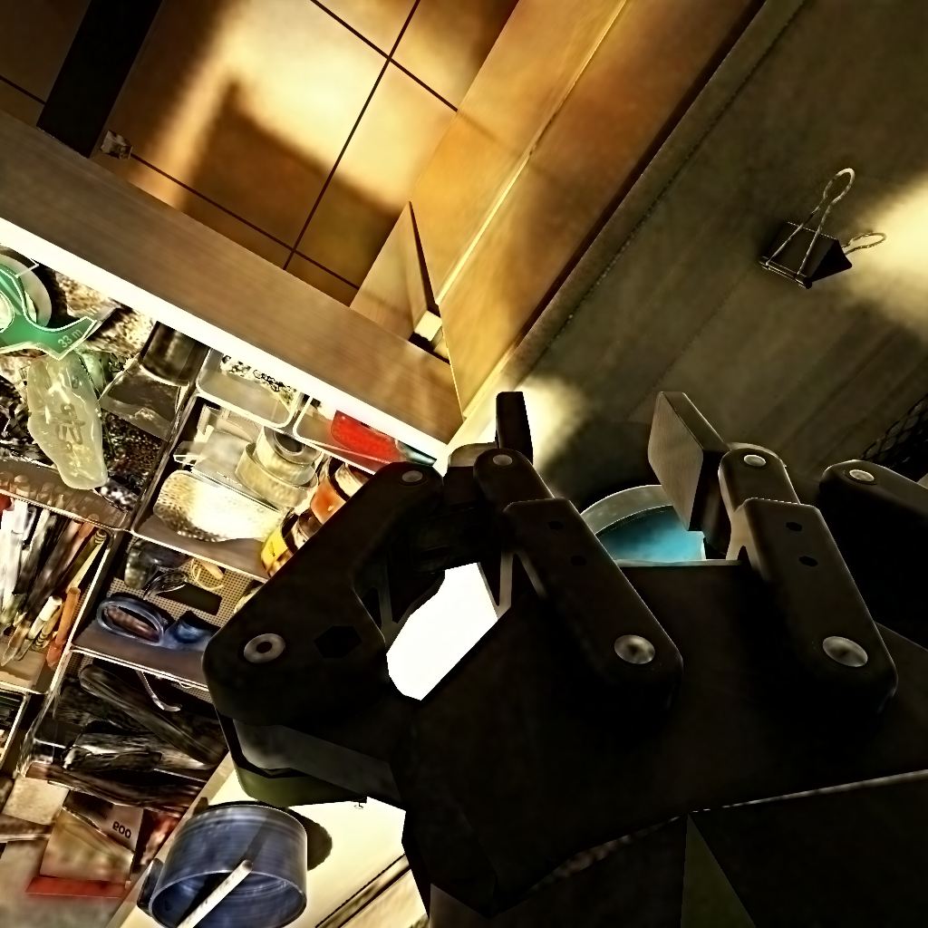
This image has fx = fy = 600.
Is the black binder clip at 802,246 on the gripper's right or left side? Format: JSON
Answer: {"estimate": "right"}
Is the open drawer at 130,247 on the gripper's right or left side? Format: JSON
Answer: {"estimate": "left"}
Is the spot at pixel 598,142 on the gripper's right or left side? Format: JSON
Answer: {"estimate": "right"}
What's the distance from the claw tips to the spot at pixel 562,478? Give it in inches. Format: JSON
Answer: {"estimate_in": 6.0}
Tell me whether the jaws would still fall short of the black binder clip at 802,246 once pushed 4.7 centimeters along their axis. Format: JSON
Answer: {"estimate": true}
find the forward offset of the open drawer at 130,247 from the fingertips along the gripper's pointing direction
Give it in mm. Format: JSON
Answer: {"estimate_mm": 202}
